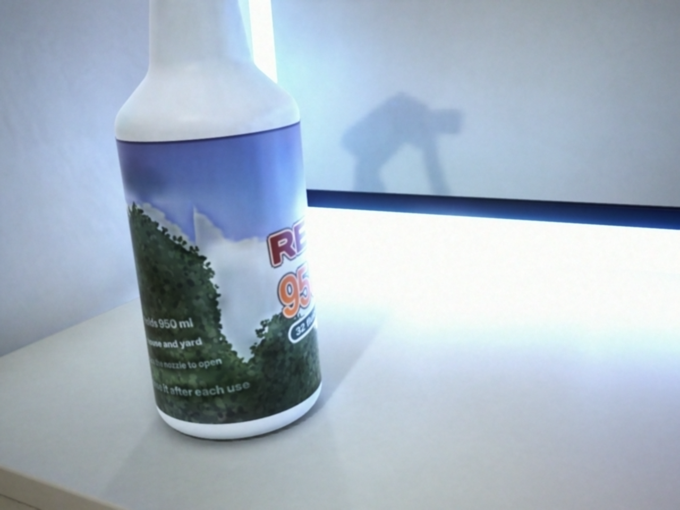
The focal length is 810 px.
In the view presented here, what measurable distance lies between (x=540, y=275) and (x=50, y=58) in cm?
37.1

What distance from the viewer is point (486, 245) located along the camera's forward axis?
0.68m

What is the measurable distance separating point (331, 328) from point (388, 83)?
23.1cm

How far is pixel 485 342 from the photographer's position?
1.563 ft

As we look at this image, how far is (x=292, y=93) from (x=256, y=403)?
385 mm

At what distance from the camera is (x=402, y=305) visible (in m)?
0.55

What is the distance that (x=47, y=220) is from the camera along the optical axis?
53.4cm

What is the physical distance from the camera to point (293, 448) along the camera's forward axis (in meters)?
0.37

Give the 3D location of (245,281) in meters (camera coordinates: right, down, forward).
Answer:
(-0.042, 0.012, 0.358)

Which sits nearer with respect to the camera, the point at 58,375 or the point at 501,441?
the point at 501,441

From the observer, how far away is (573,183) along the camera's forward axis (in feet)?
1.94

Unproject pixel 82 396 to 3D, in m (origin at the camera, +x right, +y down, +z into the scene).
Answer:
(-0.142, 0.078, 0.445)

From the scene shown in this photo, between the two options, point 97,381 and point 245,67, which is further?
point 97,381

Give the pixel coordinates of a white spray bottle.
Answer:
(221, 134)

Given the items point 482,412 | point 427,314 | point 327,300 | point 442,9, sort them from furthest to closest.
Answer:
point 442,9 → point 327,300 → point 427,314 → point 482,412

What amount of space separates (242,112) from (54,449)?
18.8 cm

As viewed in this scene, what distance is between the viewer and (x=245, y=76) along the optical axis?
1.163 ft

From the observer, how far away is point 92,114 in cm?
55.9
